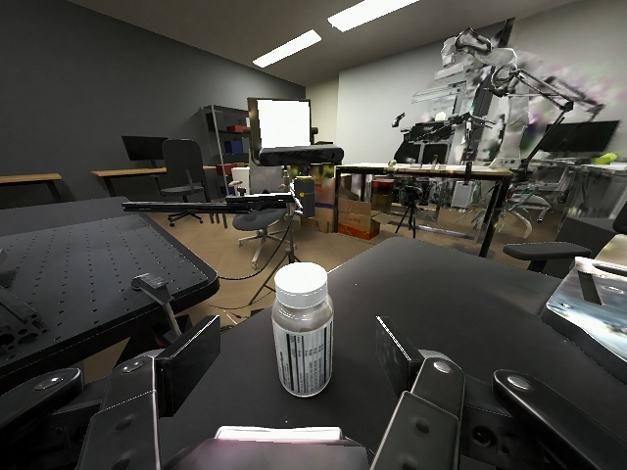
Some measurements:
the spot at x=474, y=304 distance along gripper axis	14.5 centimeters
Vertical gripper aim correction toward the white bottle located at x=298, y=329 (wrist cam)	Down
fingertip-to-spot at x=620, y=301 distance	40.2 centimeters
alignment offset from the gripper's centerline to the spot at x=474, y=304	22.7 centimeters to the right and 4.6 centimeters down
